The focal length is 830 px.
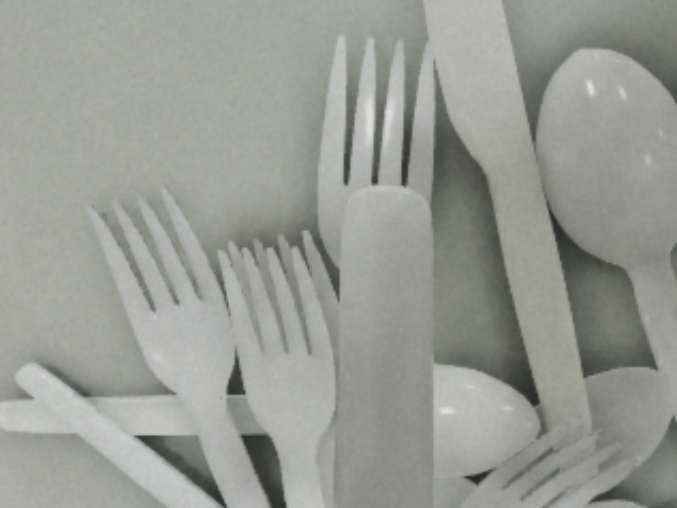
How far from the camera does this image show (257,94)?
18.9cm

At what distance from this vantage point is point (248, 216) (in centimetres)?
20.3

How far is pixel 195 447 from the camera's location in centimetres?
23.7

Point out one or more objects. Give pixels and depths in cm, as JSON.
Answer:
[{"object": "white knife", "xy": [530, 237], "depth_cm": 18.9}]

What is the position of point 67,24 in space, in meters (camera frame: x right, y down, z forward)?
(-0.060, -0.051, 0.186)

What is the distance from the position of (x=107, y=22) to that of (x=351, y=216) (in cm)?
12.6

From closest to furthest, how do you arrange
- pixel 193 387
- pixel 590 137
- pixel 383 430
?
pixel 383 430 < pixel 590 137 < pixel 193 387

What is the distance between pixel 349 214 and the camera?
0.266 ft

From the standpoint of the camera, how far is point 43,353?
227mm

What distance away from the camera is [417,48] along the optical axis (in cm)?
18.1

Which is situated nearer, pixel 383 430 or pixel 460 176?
pixel 383 430

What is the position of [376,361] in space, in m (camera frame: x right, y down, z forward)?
(0.004, 0.011, 0.086)

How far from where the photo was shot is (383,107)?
0.187 meters

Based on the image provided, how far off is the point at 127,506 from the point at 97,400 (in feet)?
0.139

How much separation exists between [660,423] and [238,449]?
11.1cm

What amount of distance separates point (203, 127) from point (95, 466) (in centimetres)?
11.3

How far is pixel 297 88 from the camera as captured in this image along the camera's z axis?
0.614ft
